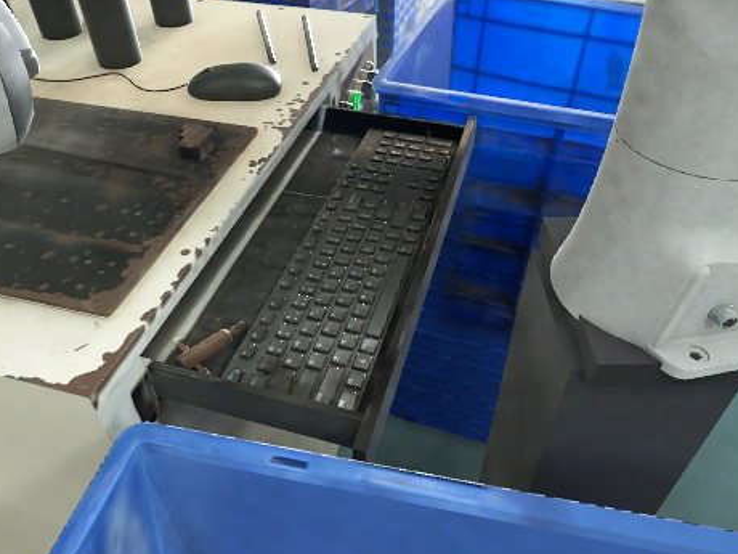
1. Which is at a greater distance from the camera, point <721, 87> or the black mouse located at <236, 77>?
The black mouse located at <236, 77>.
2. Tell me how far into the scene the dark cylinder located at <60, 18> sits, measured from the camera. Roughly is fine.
Roughly 90 cm.
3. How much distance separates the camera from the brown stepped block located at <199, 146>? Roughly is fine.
Roughly 65 cm.
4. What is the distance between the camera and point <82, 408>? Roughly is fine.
Roughly 45 cm.
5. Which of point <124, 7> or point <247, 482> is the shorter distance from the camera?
Point <247, 482>.
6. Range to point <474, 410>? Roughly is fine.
Roughly 127 cm.
